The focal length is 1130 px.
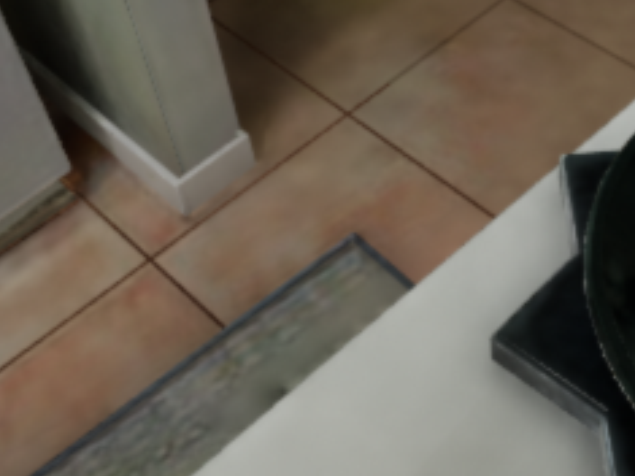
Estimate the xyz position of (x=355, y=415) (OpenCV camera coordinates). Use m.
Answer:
(0.009, 0.039, 0.251)

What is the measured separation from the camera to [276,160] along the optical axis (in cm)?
156.2

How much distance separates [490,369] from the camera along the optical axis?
0.254 meters

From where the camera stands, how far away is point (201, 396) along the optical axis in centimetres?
133.5

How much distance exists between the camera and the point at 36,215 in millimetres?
1546

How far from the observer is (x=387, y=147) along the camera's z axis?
1550 millimetres

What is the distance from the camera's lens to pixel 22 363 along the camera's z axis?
1.406 m

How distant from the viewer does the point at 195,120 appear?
4.777 ft

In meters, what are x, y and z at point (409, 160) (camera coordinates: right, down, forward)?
(0.126, -0.105, 1.529)

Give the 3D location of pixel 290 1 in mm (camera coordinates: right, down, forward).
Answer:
(-41, -370, 1771)

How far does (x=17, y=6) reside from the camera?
1.622 m

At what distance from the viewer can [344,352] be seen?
0.262 metres
